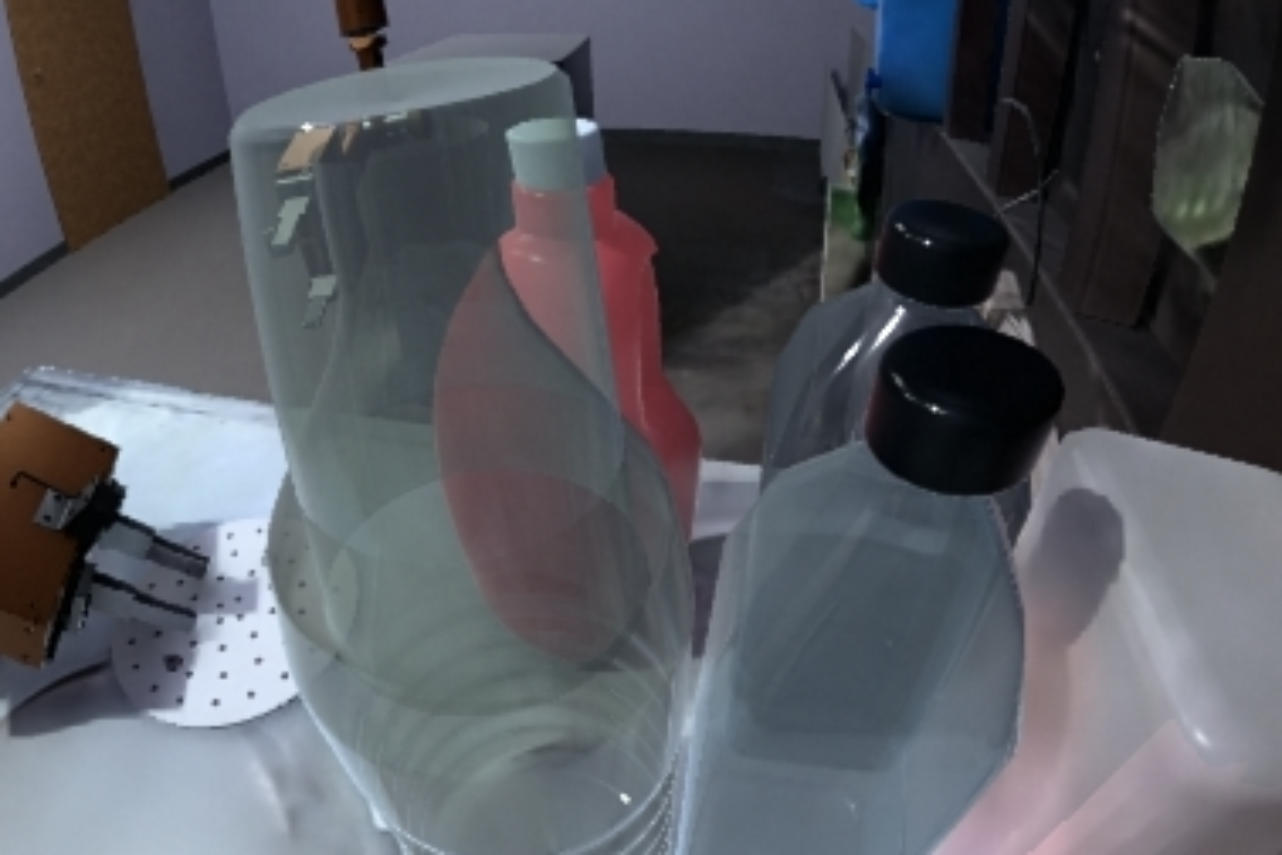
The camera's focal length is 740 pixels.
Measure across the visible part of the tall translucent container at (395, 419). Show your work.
True size ≈ 5.5 cm
Edges: (261, 341), (599, 288)
Apparent size = √((599 - 261)² + (341 - 288)²) = 342 px
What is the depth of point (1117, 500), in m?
0.158
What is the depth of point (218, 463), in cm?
52.6
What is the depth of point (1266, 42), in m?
0.229
